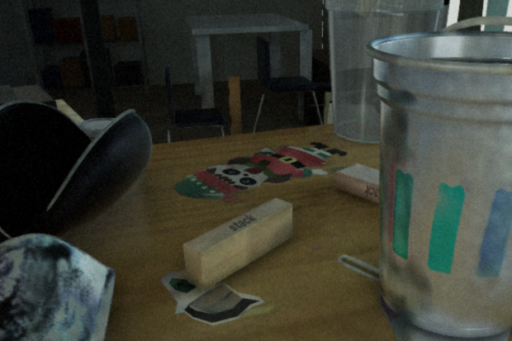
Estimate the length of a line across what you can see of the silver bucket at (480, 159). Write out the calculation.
True size ~ 14.7 cm
Endpoints: (480, 30), (480, 336)
Size in pixels = 336 - 30 = 306 px
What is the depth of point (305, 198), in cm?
36.3
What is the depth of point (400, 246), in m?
0.218
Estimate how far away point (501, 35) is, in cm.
23.7
